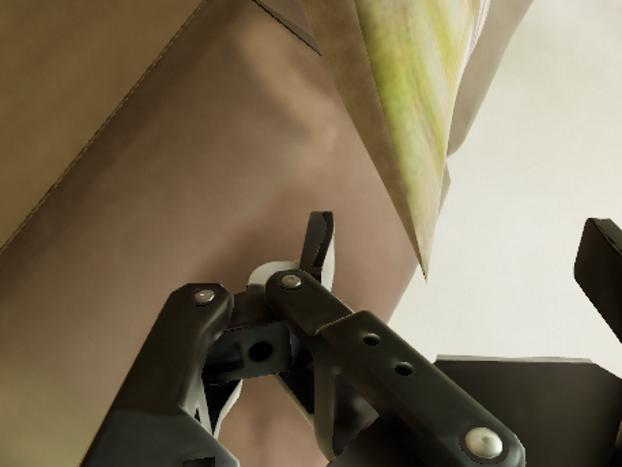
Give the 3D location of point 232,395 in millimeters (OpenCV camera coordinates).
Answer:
(-18, 37, 117)

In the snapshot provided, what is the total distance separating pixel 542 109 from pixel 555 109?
0.044 m

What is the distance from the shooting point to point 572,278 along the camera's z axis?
3.813ft

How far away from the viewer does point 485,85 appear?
81.4cm

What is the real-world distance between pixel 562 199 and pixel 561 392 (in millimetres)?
1277

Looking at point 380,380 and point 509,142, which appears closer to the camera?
point 380,380

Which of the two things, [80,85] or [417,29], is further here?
[80,85]

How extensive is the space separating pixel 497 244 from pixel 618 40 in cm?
81.6

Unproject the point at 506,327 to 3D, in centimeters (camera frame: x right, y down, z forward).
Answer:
(42.8, 20.5, 108.4)

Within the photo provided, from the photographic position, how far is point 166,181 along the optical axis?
21.40 inches

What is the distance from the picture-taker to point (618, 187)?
1277mm

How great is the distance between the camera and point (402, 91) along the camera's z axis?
0.197 metres

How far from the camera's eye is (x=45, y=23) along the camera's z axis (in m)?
0.308

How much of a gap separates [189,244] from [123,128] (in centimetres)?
14.7

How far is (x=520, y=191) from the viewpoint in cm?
119.5

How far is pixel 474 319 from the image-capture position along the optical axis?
1071 millimetres

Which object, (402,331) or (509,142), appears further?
(509,142)

